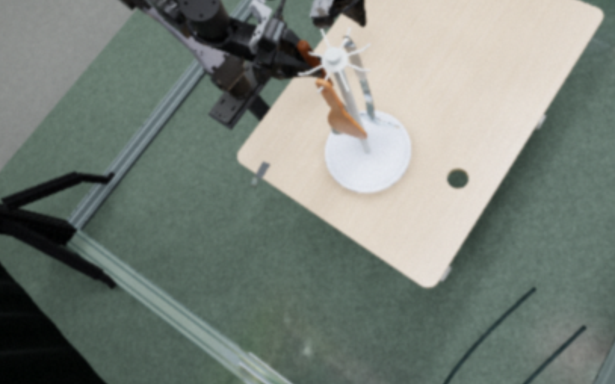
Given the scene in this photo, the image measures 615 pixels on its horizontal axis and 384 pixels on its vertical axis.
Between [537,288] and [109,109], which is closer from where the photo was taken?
[537,288]

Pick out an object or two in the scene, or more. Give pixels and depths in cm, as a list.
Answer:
- white utensil rack stand [349,170]: 104.5 cm
- metal utensil [370,109]: 89.4 cm
- wooden rice paddle [346,127]: 80.8 cm

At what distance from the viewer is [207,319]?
1737mm

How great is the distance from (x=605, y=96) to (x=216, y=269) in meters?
1.60

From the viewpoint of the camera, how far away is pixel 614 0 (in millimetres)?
1571

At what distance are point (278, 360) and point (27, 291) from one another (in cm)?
113.5

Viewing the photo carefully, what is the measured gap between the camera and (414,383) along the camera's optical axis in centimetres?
145.1

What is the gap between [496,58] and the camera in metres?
1.03

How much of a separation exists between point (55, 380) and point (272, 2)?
1714 mm

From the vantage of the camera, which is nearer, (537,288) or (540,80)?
(540,80)

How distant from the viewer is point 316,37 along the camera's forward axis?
193.7 cm

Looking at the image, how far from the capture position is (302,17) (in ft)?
6.52

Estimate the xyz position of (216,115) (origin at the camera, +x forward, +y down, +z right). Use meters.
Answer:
(1.197, -0.202, -0.232)

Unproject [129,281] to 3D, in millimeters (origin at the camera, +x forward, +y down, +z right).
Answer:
(1860, 349, -687)

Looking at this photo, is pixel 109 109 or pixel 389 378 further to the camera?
pixel 109 109

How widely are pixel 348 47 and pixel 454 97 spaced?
45.0 centimetres

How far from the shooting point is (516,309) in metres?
1.41

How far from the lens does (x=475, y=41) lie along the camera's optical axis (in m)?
1.06
